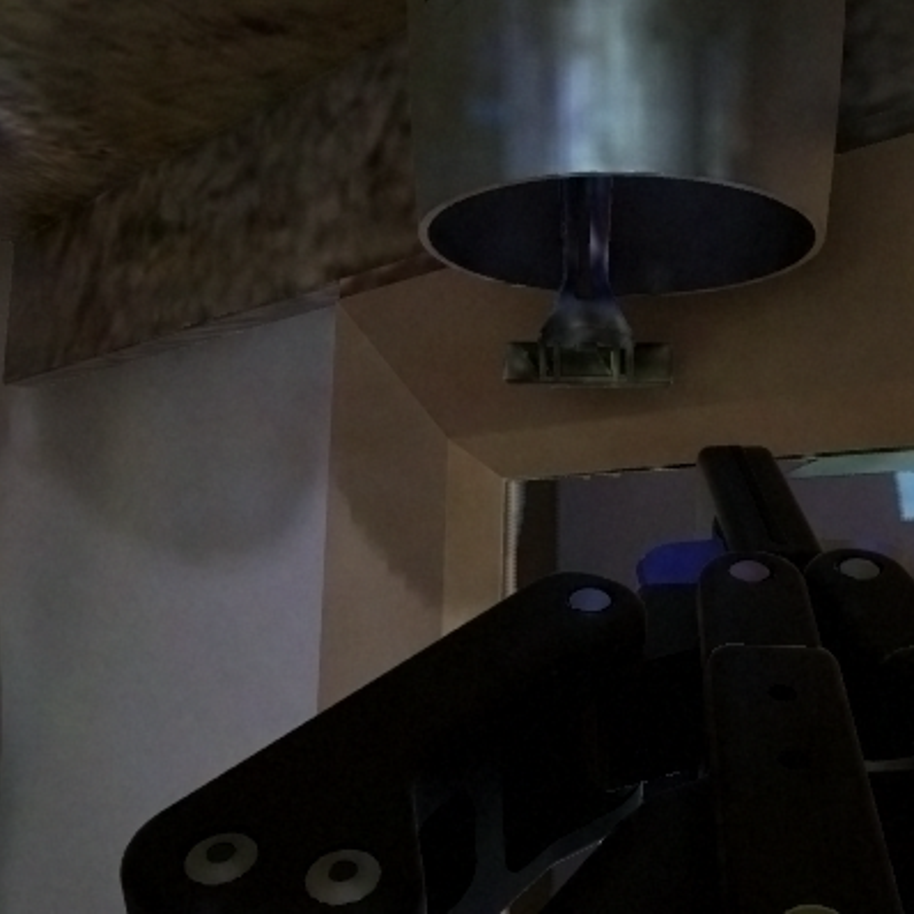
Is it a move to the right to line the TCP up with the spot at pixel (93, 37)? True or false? false
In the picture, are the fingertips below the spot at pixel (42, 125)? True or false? true
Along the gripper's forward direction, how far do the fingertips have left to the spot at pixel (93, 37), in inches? 9.6 in
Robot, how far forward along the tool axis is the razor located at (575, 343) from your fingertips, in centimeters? 9.2 cm
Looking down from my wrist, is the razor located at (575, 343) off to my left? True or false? true
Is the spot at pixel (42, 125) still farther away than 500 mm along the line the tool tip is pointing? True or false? false
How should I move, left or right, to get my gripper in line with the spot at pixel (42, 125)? left
